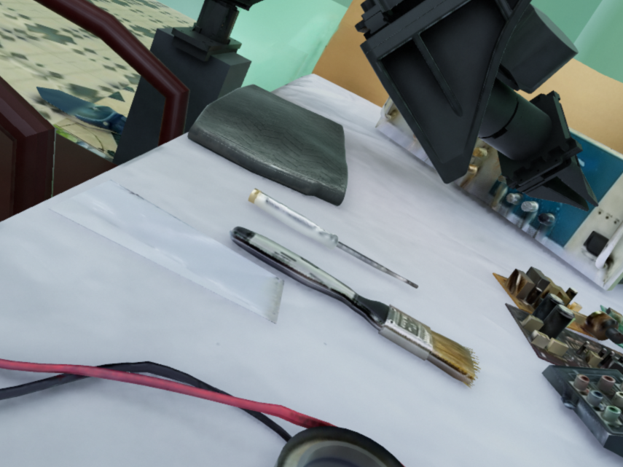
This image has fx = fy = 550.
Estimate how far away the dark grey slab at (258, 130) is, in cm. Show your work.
Actual size: about 16.5 cm
Edges: (206, 106), (348, 172)
Size in pixels = sqrt((348 - 206)^2 + (172 - 106)^2) = 157 px
Depth = focal length * actual size / size in pixels = 550 * 16.5 / 157 = 57.8 cm
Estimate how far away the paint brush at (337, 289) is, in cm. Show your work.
Actual size: about 17.6 cm
Edges: (232, 227), (474, 370)
Size in pixels = sqrt((474 - 232)^2 + (370 - 227)^2) = 281 px
Depth = focal length * actual size / size in pixels = 550 * 17.6 / 281 = 34.4 cm
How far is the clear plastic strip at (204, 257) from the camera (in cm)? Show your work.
Actual size: about 13.9 cm
Edges: (79, 193), (281, 296)
Size in pixels = sqrt((281 - 79)^2 + (296 - 193)^2) = 227 px
Depth = focal length * actual size / size in pixels = 550 * 13.9 / 227 = 33.7 cm
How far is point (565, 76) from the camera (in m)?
1.122
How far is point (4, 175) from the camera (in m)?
0.720
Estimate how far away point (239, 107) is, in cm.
62.2
